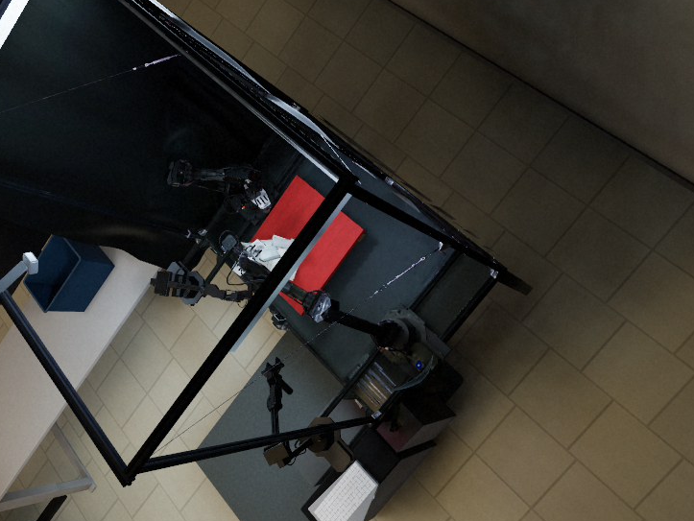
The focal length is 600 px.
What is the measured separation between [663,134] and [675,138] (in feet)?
0.185

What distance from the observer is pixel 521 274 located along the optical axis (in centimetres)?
293.2

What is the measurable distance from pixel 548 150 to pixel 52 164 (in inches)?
86.56

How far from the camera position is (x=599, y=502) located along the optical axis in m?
2.642

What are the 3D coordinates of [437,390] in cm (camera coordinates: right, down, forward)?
(42.7, 61.3, 284.6)

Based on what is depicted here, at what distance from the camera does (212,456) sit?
1455mm

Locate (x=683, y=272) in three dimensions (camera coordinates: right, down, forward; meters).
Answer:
(1.467, 0.050, 2.626)

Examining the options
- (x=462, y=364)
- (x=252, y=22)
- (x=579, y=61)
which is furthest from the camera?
(x=252, y=22)

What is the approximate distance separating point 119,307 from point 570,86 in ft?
7.840

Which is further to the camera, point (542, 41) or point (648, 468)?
point (648, 468)

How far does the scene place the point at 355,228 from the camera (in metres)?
2.419

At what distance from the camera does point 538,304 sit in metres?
2.876

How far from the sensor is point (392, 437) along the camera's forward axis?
8.461 ft

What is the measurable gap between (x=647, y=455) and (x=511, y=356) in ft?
2.299

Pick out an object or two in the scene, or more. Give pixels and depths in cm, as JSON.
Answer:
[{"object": "keyboard", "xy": [357, 483], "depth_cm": 259.7}]

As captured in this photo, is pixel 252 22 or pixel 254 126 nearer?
pixel 254 126

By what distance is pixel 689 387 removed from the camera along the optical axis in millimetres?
2555

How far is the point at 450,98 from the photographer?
10.597ft
